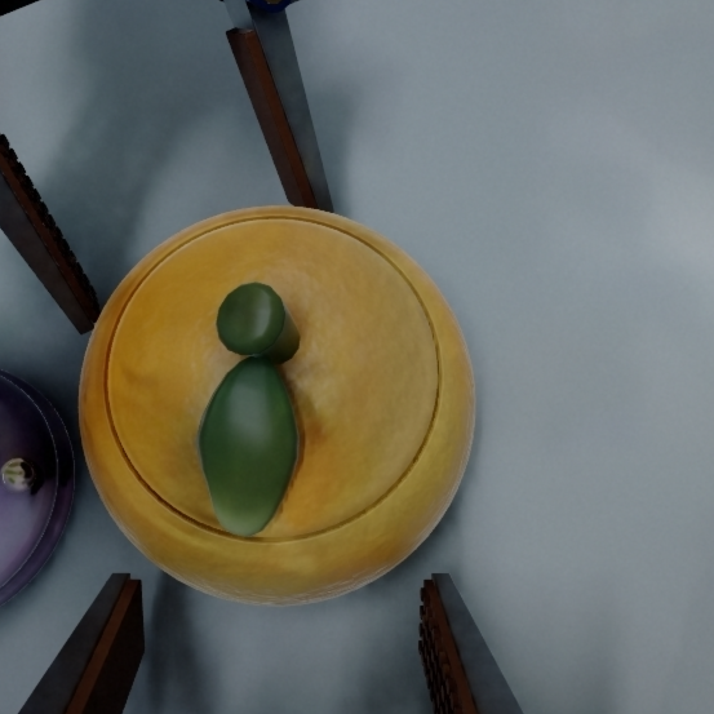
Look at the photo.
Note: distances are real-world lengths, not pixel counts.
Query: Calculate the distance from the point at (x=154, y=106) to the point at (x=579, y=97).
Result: 15.3 centimeters
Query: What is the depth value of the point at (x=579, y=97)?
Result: 25.0 centimeters
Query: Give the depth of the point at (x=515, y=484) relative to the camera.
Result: 20.8 centimeters
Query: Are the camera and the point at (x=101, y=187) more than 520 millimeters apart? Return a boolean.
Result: false
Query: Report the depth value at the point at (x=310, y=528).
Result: 13.9 centimeters
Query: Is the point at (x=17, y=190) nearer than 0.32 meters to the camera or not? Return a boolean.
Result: true
